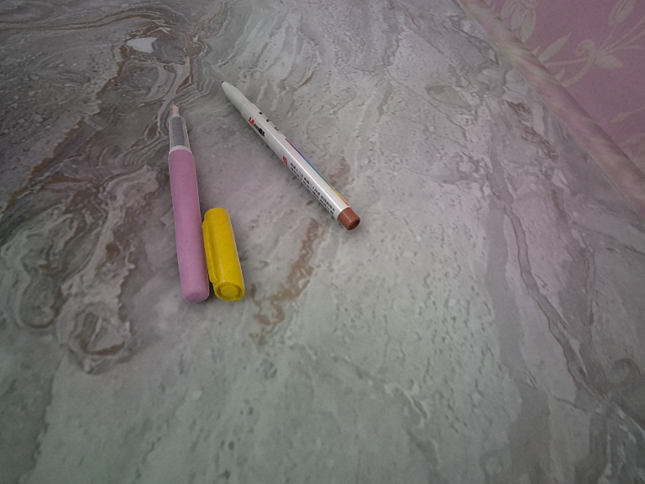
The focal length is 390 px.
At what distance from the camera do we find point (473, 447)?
14.2 cm

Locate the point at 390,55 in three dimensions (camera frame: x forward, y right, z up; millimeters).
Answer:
(319, 56, 153)

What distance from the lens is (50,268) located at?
0.500 ft

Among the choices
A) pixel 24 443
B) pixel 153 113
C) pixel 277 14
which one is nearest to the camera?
pixel 24 443

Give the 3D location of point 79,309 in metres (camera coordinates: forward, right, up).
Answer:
(0.145, -0.091, -0.025)

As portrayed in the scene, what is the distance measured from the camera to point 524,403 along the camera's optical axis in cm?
15.6

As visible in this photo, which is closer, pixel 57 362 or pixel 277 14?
pixel 57 362

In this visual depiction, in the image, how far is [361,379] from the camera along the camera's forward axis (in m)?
0.149

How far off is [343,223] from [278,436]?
0.097 meters

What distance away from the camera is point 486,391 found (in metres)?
0.156

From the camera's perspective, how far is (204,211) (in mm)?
184

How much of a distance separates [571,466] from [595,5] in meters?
0.354

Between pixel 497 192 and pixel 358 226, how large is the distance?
3.89 inches

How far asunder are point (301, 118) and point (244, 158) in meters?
0.053

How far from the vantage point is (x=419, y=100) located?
0.932 ft

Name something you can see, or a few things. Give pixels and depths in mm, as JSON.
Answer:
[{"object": "pink pen", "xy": [196, 273], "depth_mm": 151}, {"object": "white pen", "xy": [302, 170], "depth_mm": 200}, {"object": "yellow pen cap", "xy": [222, 249], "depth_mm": 158}]

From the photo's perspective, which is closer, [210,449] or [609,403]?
[210,449]

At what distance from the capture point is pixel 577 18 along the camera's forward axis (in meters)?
0.335
